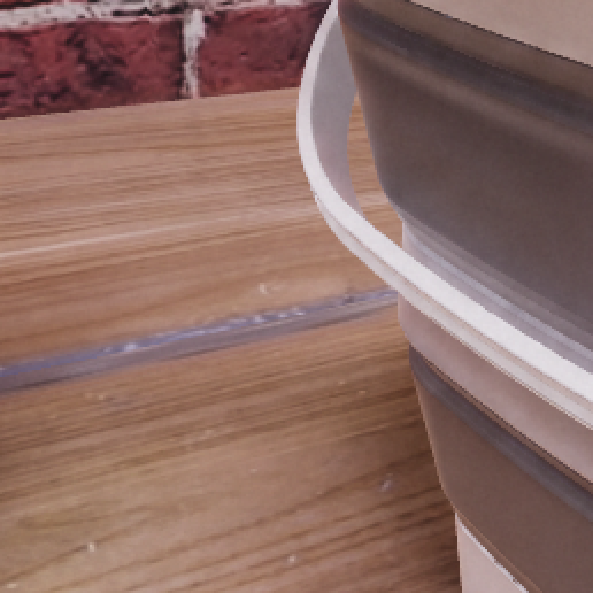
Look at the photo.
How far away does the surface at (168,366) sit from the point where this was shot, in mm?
About 417 millimeters.
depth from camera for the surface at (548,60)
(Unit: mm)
About 169 millimeters.
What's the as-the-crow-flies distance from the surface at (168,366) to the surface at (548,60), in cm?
About 26.6 centimeters.
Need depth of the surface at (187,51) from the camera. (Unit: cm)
About 67.9 centimeters.
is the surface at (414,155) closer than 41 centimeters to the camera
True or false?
True.
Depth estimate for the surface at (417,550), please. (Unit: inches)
About 12.9 inches.
